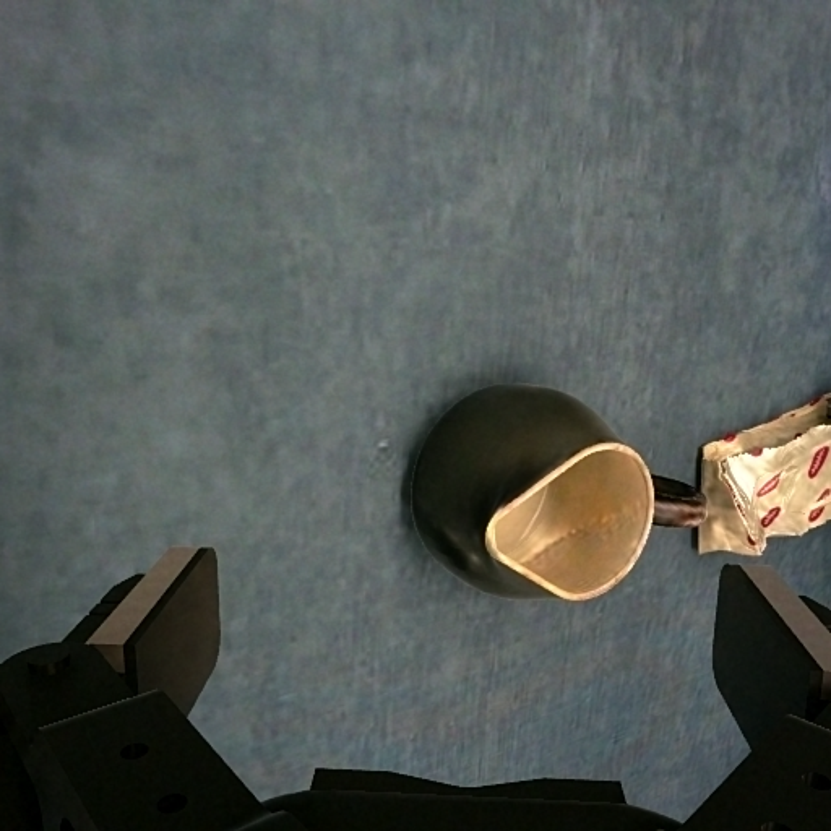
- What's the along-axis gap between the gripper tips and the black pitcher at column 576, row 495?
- Roughly 228 mm.
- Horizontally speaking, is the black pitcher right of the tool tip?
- yes
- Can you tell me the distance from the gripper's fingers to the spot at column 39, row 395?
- I estimate 179 mm.
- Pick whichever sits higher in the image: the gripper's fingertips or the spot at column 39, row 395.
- The spot at column 39, row 395 is higher in the image.
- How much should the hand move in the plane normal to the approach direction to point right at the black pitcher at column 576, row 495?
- It's 52 mm right and 57 mm down.
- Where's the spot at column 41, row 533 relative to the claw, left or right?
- Easy: left.
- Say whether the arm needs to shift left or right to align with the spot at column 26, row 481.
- That's left.
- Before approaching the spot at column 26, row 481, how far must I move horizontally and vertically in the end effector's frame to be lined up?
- You'd move 140 mm left and 18 mm down.
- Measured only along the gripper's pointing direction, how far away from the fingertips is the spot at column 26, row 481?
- The spot at column 26, row 481 is 114 mm ahead.
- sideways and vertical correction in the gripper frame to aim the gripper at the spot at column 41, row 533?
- You'd move 138 mm left and 36 mm down.
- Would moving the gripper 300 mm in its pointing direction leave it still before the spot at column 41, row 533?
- no
